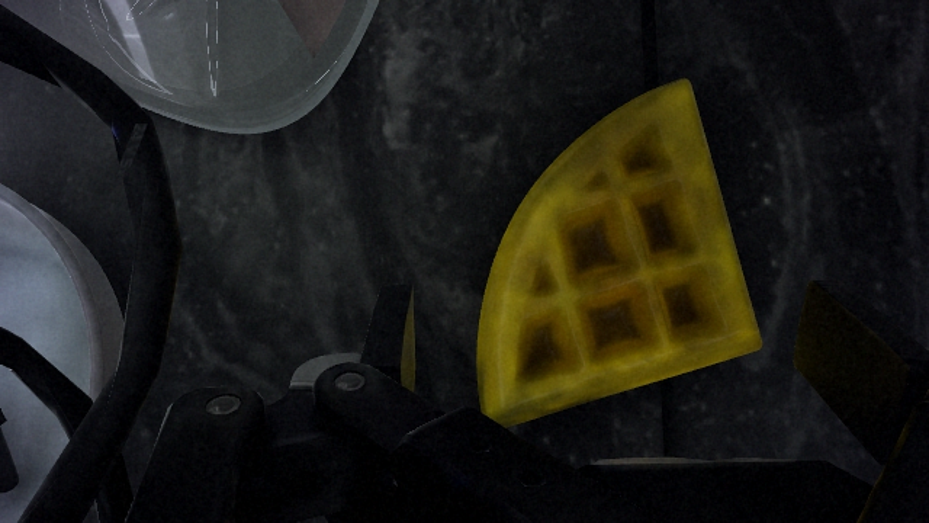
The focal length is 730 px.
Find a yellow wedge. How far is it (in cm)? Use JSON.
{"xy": [603, 308], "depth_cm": 20.6}
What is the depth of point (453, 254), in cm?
23.6
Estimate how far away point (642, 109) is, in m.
0.20
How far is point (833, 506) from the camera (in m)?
0.09
